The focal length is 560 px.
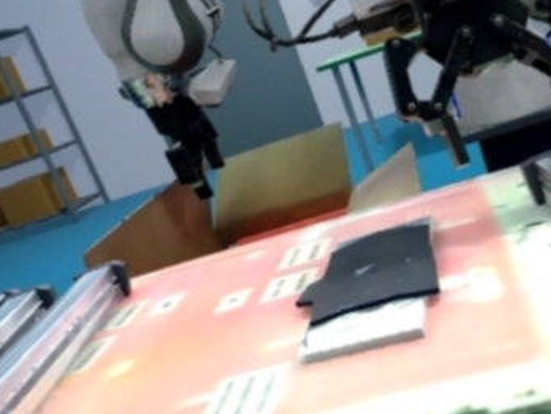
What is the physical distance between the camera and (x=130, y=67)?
32.53 inches

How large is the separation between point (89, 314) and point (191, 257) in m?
0.455

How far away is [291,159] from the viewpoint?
1115mm

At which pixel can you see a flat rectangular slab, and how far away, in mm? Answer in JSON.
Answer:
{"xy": [356, 332], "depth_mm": 357}

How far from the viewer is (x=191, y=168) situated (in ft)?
2.871

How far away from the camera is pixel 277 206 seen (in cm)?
109.0

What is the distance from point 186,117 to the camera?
87.7 cm

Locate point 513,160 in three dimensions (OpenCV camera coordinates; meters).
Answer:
(0.339, -0.065, 0.743)

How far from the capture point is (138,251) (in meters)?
0.858

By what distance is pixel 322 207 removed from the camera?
1.063 m

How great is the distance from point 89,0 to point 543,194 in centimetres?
64.2

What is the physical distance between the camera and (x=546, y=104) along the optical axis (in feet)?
2.180

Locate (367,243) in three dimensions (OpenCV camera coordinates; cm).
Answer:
(8.0, 2.9, 46.9)
